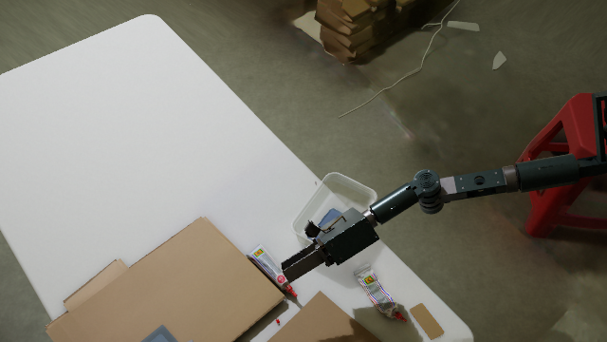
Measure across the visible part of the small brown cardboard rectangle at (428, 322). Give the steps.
Actual size ~ 7.0 cm
Opposite edges: (415, 305), (438, 336)
Size in pixels = sqrt((438 - 415)**2 + (336 - 305)**2) = 39 px
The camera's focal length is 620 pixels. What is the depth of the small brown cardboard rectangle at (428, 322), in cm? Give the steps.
Distance from the camera = focal length * actual size / size in pixels = 620 * 7.0 / 39 = 111.3 cm
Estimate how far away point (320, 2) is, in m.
2.72
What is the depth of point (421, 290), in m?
1.21
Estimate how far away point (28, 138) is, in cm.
142.4
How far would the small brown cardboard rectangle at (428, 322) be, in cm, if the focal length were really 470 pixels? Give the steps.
Distance from the camera = focal length * actual size / size in pixels = 470 * 7.0 / 39 = 84.4 cm
